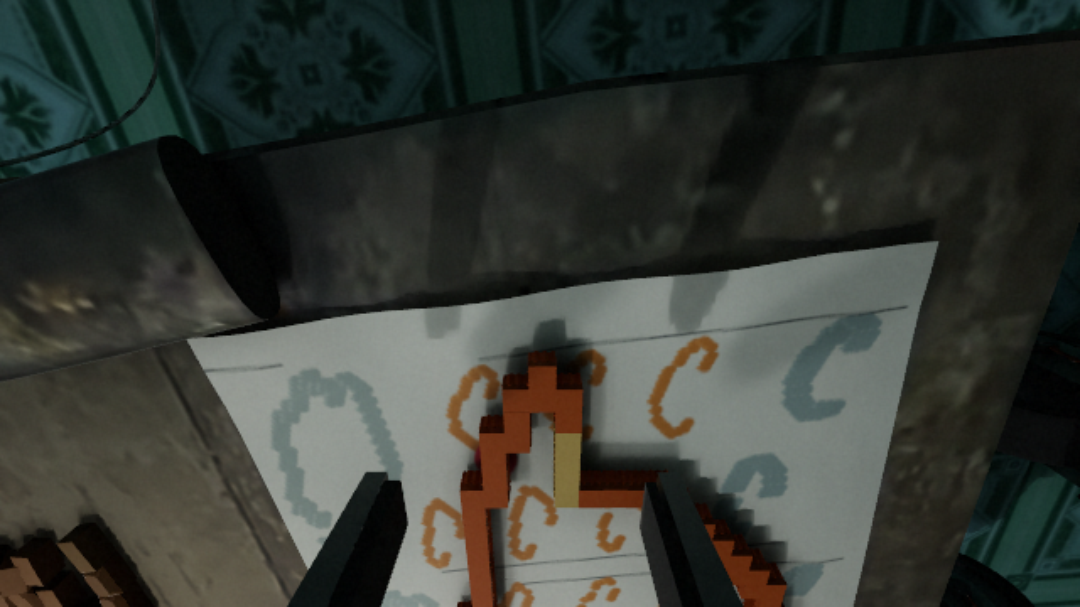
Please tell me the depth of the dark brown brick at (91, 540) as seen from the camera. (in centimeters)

Close to 12.3 centimeters.

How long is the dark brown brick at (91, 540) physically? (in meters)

I make the dark brown brick at (91, 540) about 0.013 meters.

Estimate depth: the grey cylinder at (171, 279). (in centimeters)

About 7.9 centimeters from the camera.

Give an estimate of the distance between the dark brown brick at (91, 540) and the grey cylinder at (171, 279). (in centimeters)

~10.6 centimeters

